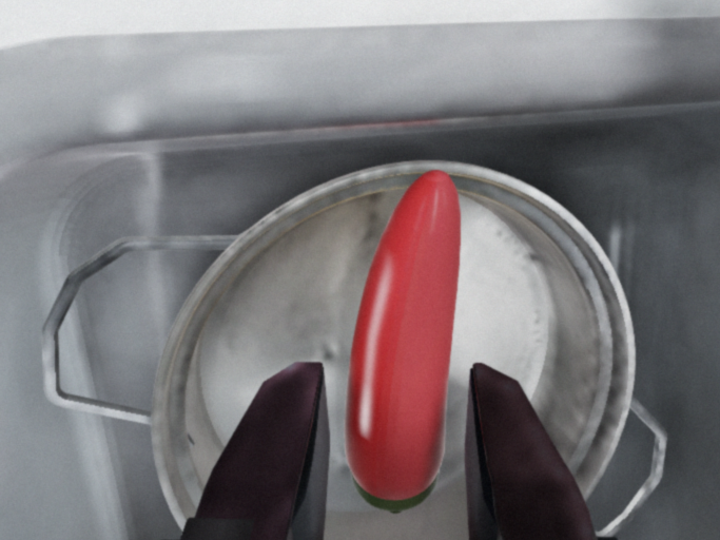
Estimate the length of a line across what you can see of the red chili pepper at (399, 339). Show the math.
Real span ≈ 1.9 cm
Edges: (353, 336), (452, 344)
Span in pixels = √((452 - 353)² + (344 - 336)²) = 99 px
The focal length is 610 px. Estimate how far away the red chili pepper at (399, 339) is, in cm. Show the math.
Distance = focal length × real span / span in pixels = 610 × 1.9 / 99 = 11.7 cm
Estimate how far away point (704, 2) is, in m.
0.097
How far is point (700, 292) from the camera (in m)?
0.159
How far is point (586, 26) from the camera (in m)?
0.091
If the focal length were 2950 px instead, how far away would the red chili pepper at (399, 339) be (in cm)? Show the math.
Distance = focal length × real span / span in pixels = 2950 × 1.9 / 99 = 56.6 cm
